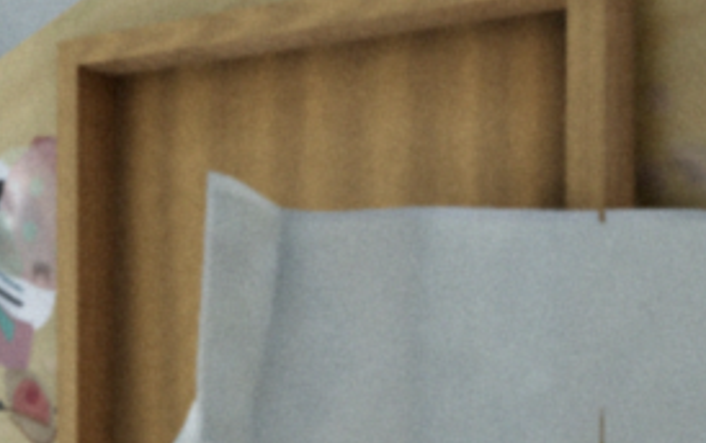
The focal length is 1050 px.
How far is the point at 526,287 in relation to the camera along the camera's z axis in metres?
0.226

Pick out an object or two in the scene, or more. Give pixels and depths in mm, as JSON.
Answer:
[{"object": "wooden tray wall", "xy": [611, 45], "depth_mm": 239}]

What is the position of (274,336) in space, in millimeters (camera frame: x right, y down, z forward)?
(-15, 22, 203)

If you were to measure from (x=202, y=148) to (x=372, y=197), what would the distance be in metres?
0.058

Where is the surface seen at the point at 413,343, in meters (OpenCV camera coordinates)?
(0.012, 0.026, 0.221)

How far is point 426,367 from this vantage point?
0.221 meters

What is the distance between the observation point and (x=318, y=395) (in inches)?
8.18

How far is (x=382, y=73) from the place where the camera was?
0.277 meters

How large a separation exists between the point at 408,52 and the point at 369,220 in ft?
0.237

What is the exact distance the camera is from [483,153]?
26.3 centimetres

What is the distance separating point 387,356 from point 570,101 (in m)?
0.069

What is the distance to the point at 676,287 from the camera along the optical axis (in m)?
0.234

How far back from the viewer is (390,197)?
10.79 inches

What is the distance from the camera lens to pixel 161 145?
31.1 cm
